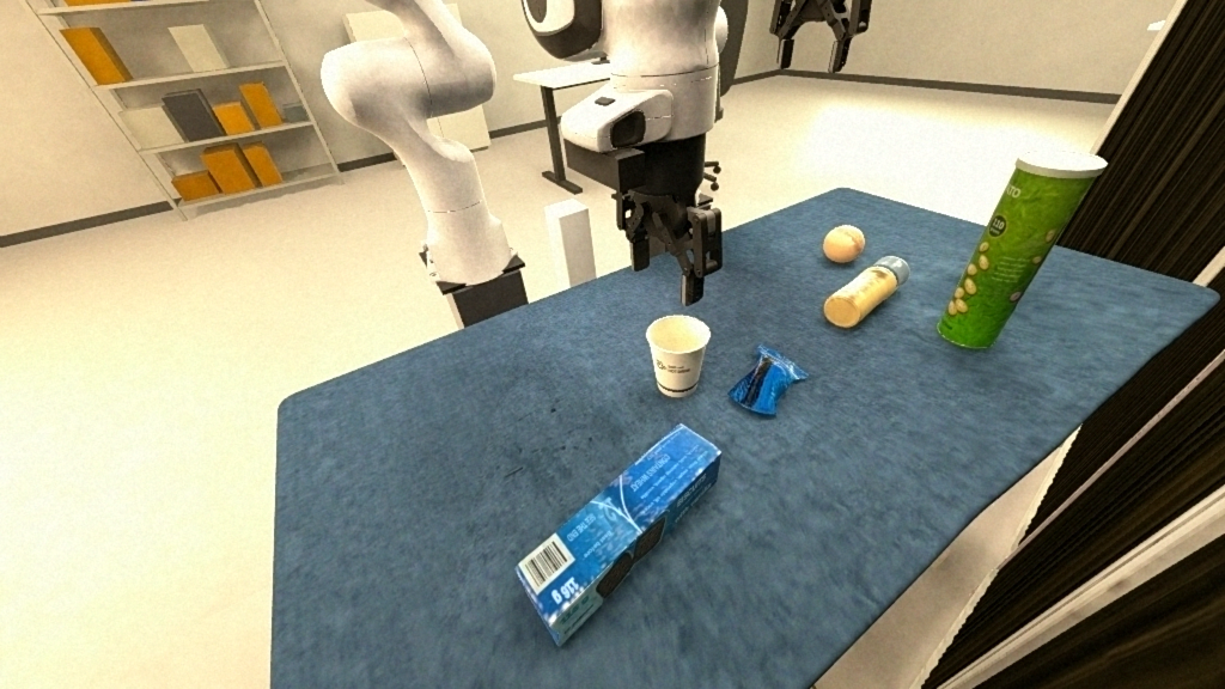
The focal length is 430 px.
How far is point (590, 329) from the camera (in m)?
0.685
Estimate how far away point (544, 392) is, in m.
0.582
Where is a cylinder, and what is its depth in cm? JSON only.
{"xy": [876, 281], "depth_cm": 63.5}
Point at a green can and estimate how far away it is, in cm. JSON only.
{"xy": [974, 304], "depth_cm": 55.0}
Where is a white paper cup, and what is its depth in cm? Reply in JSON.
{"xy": [682, 371], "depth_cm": 51.8}
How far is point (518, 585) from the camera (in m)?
0.391
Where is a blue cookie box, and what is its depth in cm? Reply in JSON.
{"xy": [690, 471], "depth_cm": 40.9}
